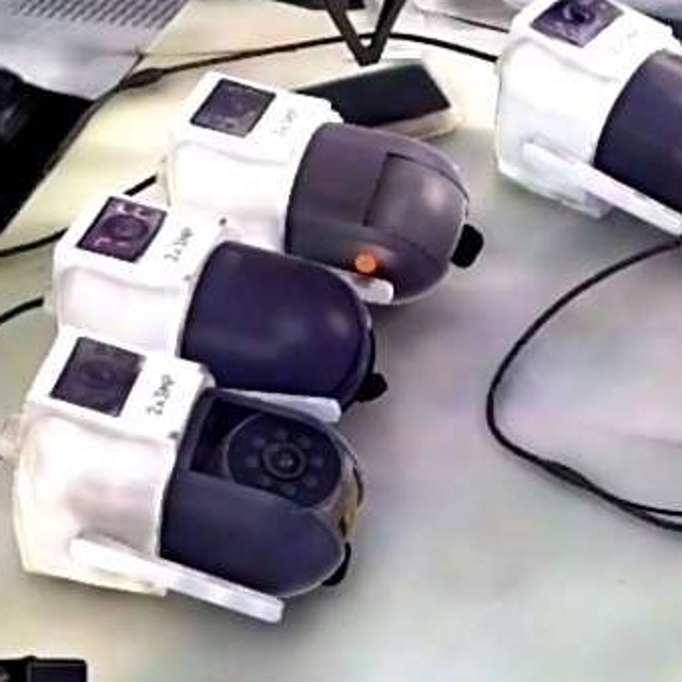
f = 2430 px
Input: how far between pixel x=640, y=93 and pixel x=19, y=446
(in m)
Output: ~0.51 m
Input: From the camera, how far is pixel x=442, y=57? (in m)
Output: ~1.90 m
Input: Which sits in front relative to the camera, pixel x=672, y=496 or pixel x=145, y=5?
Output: pixel x=672, y=496
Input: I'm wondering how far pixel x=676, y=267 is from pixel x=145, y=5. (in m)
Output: ~0.67 m
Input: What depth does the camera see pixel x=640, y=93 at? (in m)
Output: ~1.63 m
